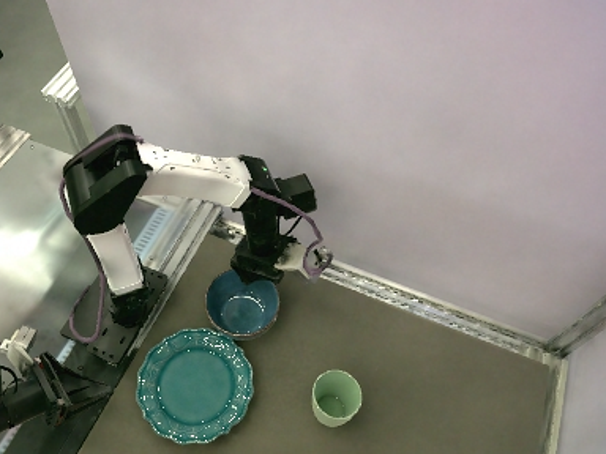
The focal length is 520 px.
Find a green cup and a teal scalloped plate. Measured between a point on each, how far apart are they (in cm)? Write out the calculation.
Green cup: at (333, 387), depth ≈ 91.4 cm
Teal scalloped plate: at (216, 383), depth ≈ 94.9 cm
Difference in the image plane ≈ 20.5 cm
Depth difference = 94.9 - 91.4 = 3.5 cm
Total distance = √(difference in the image plane² + depth difference²) = √(20.5² + 3.5²) = 20.8 cm
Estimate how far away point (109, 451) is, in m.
0.900
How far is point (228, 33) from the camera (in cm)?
77.9
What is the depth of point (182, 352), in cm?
98.2
